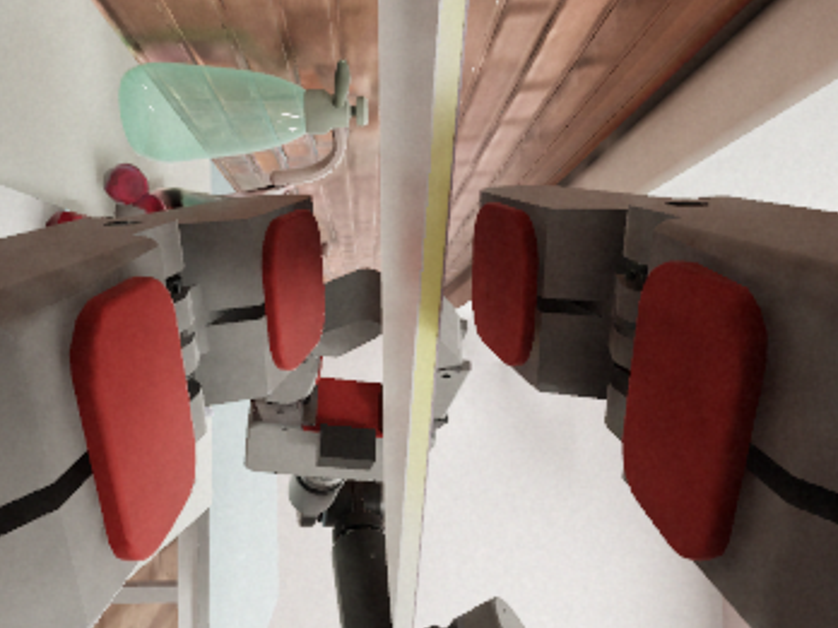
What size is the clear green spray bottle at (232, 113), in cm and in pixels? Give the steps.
Actual size: about 19.9 cm
Opposite edges: (121, 113), (303, 113)
Apparent size = 303 - 121 = 182 px
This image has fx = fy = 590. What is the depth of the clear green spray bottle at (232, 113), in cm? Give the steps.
Depth = focal length * actual size / apparent size = 590 * 19.9 / 182 = 64.5 cm
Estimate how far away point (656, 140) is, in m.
0.84
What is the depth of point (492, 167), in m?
1.16
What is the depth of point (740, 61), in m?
0.65
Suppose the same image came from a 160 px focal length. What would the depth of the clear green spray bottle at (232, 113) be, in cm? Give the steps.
Depth = focal length * actual size / apparent size = 160 * 19.9 / 182 = 17.5 cm
